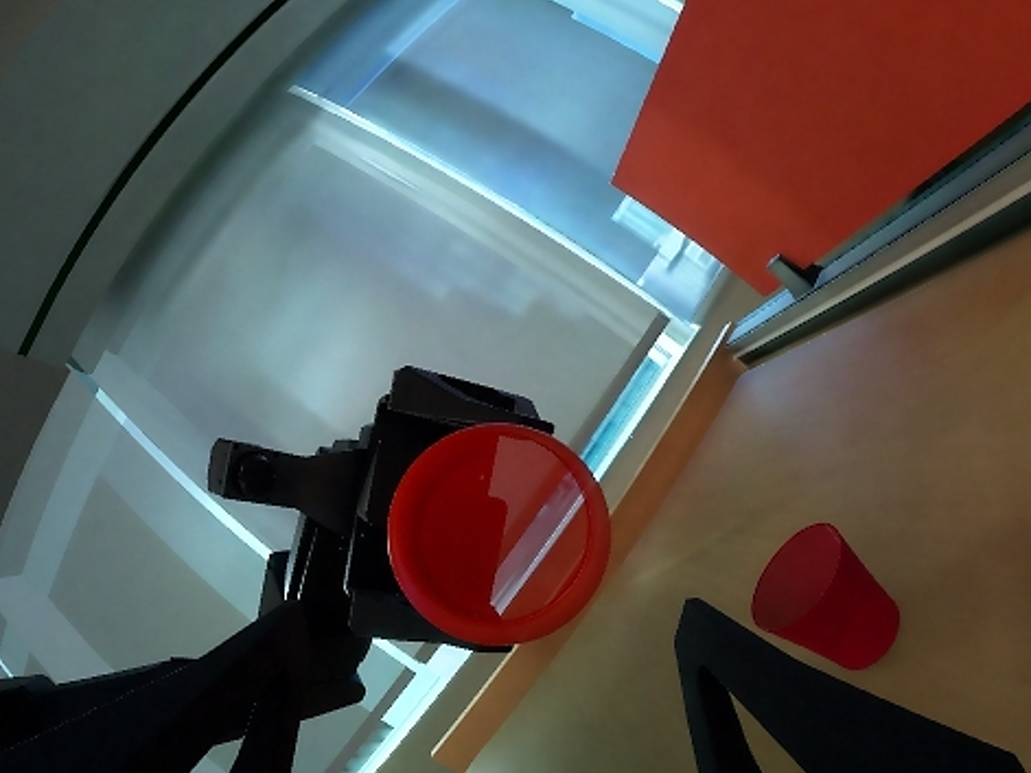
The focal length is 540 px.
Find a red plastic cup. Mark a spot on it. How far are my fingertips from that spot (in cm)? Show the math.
Where the fingertips would meet: at (493, 628), depth ~ 10.8 cm
Red plastic cup: at (484, 568), depth ~ 12.6 cm
Forward = object depth - fingertip depth = 12.6 - 10.8 = 1.8 cm
Right of the fingertips ~ -0.2 cm
Down from the fingertips ~ -0.8 cm
Straight-line distance = sqrt(forward**2 + right**2 + down**2) = sqrt(1.8**2 + (-0.2)**2 + (-0.8)**2) = 2.0 cm
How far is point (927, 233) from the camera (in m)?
0.42
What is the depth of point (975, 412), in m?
0.29
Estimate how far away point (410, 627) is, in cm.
19.2
